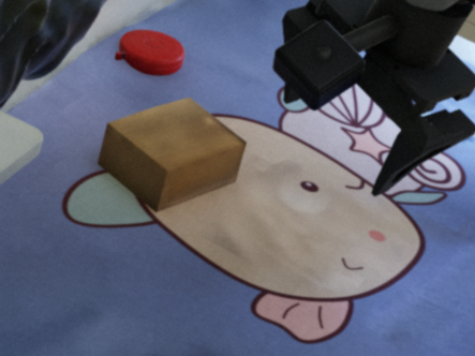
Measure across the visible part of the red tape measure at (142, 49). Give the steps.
True size ≈ 5.2 cm
Edge pixels: (119, 43), (183, 61)
Size in pixels = √((183 − 119)² + (61 − 43)²) = 66 px
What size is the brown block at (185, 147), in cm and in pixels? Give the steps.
True size ≈ 9.5 cm
Edge pixels: (111, 174), (233, 131)
Size in pixels = √((233 − 111)² + (174 − 131)²) = 129 px
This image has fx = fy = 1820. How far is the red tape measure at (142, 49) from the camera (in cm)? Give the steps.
Depth = focal length × true size / size in pixels = 1820 × 5.2 / 66 = 143.4 cm
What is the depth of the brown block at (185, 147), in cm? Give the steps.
Depth = focal length × true size / size in pixels = 1820 × 9.5 / 129 = 134.0 cm
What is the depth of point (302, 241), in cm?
128.7
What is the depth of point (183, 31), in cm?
148.9
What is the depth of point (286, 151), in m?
1.383
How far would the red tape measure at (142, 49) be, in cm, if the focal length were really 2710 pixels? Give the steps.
Depth = focal length × true size / size in pixels = 2710 × 5.2 / 66 = 213.5 cm
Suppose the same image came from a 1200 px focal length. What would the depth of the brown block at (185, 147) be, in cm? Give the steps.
Depth = focal length × true size / size in pixels = 1200 × 9.5 / 129 = 88.4 cm
